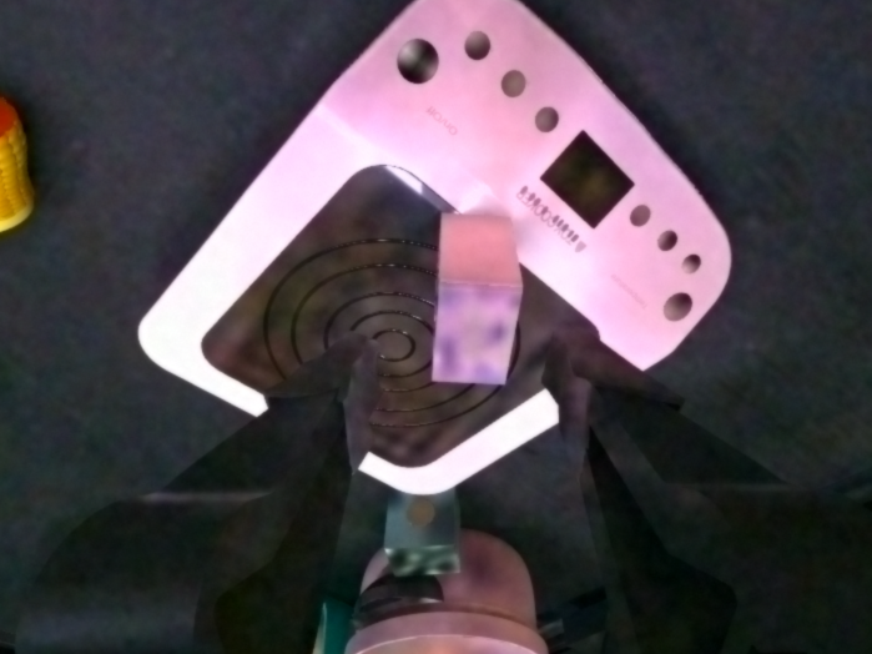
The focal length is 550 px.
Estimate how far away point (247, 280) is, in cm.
18.7
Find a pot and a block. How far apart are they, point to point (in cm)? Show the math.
Pot: pixel (458, 648), depth ≈ 36.9 cm
Block: pixel (459, 348), depth ≈ 15.3 cm
Offset in the image plane ≈ 23.6 cm
Depth offset = 36.9 − 15.3 = 21.6 cm
Distance = √(offset in the image plane² + depth offset²) = √(23.6² + 21.6²) = 32.0 cm
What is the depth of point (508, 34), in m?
0.152
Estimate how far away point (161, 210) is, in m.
0.211
